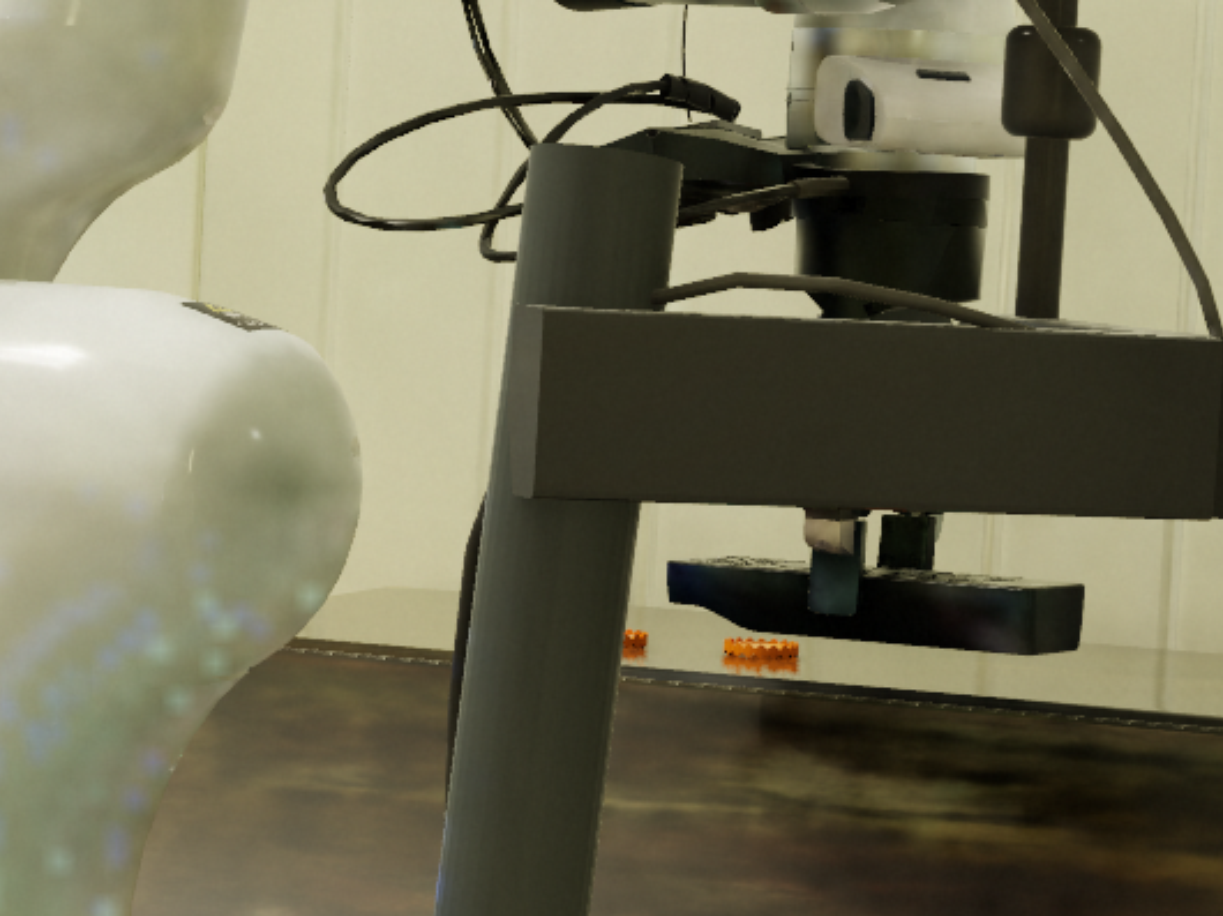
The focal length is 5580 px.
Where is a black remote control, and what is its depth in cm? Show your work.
Position in the image: (914, 603)
Opposite edges: (667, 585), (1082, 621)
Apparent size = √((1082 − 667)² + (621 − 585)²) = 417 px
Physical size ≈ 16.8 cm
Depth = focal length × physical size / apparent size = 5580 × 16.8 / 417 = 224.8 cm
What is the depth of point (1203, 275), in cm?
142.5
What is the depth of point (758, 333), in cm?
135.8
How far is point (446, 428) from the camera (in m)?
2.628
